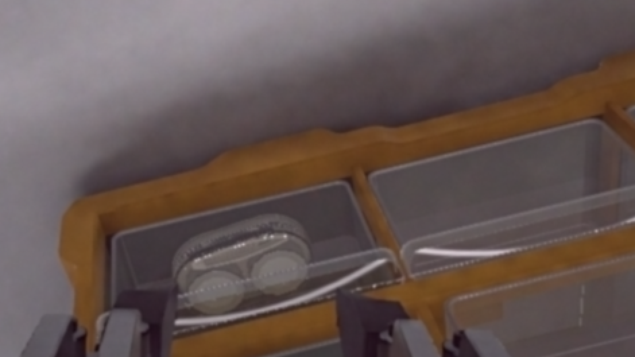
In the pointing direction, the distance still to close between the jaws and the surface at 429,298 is 4.5cm.
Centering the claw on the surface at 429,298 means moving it 6.3cm to the right and 1.7cm down.
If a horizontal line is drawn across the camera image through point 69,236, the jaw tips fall below it.
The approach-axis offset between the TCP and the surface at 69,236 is 11.1cm.
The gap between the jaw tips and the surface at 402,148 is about 15.0cm.
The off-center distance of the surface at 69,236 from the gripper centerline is 8.0cm to the left.
